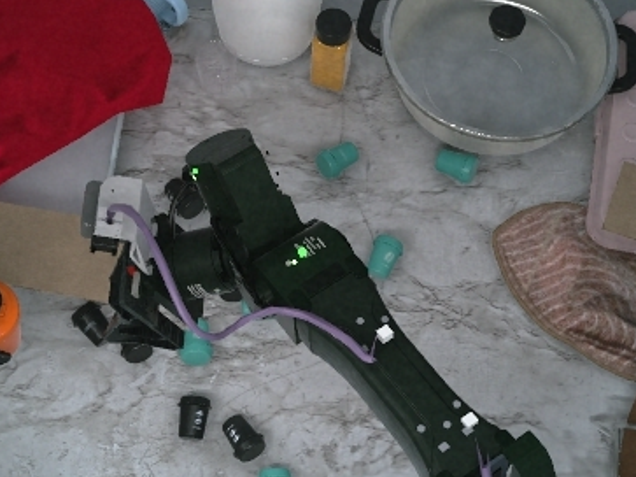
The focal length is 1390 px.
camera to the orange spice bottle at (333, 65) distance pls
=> 5.2 feet
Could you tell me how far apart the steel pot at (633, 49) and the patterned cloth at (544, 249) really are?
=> 0.8 feet
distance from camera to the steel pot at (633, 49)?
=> 5.2 feet
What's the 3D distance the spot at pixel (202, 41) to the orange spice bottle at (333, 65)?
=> 0.6 feet
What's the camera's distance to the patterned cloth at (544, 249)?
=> 5.1 feet
